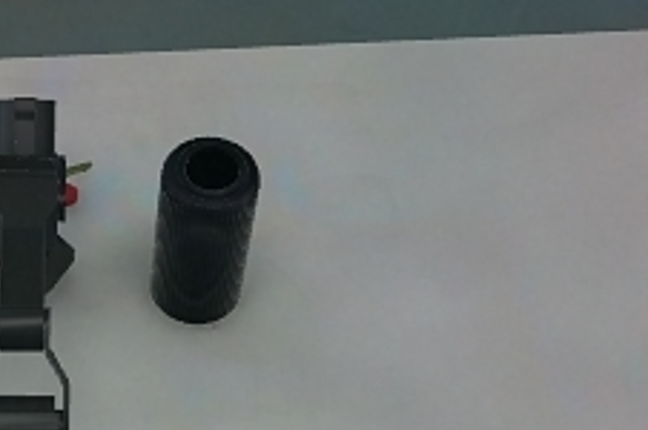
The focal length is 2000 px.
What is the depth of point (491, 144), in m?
2.155
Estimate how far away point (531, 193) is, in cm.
212.1
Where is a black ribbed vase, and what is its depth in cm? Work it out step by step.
Location: (190, 242)
Edge pixels: (155, 224), (251, 236)
Size in the image = √((251 - 155)² + (236 - 224)²) = 97 px
True size ≈ 9.3 cm
Depth = focal length · true size / size in the image = 2000 · 9.3 / 97 = 191.8 cm
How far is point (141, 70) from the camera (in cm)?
220.0
